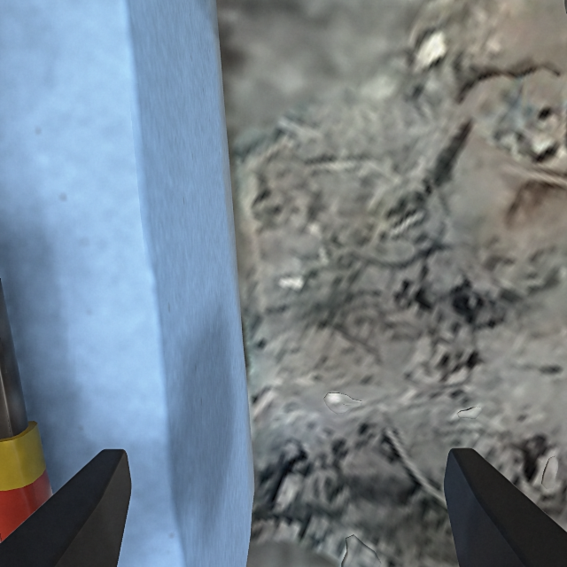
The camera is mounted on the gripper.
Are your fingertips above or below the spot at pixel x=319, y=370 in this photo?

below

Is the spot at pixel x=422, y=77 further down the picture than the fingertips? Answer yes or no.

no

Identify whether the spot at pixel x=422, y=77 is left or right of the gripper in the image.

right

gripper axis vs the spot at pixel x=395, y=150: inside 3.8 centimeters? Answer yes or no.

no

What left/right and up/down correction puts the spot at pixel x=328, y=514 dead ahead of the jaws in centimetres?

right by 2.9 centimeters, down by 22.7 centimeters

